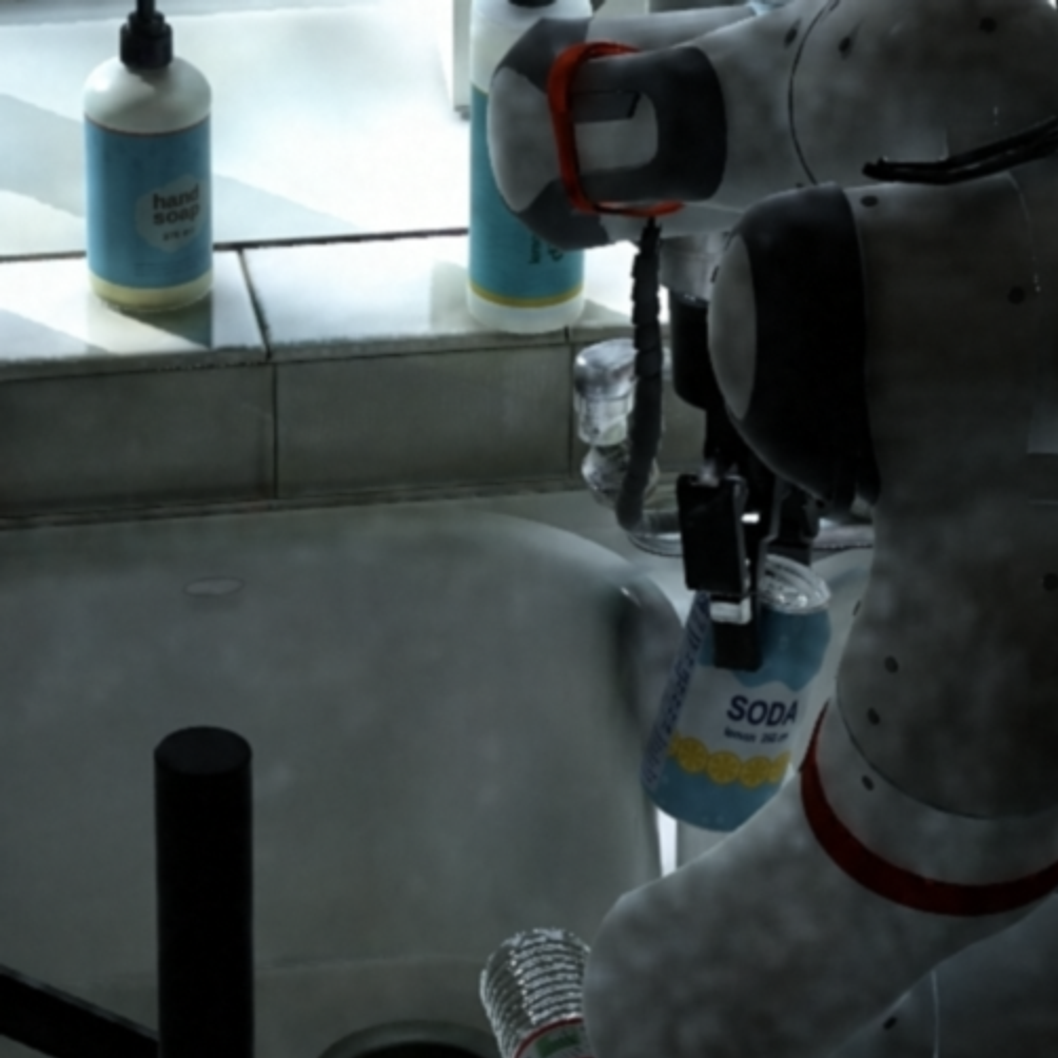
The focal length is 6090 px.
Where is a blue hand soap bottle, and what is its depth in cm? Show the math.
Position in the image: (148, 192)
Opposite edges: (147, 69), (149, 311)
Size in the image = √((149 − 147)² + (311 − 69)²) = 242 px
Physical size ≈ 12.8 cm
Distance from the camera = focal length × physical size / size in the image = 6090 × 12.8 / 242 = 322.1 cm
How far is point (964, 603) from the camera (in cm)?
221.3
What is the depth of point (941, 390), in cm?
220.7
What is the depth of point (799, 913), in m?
2.360
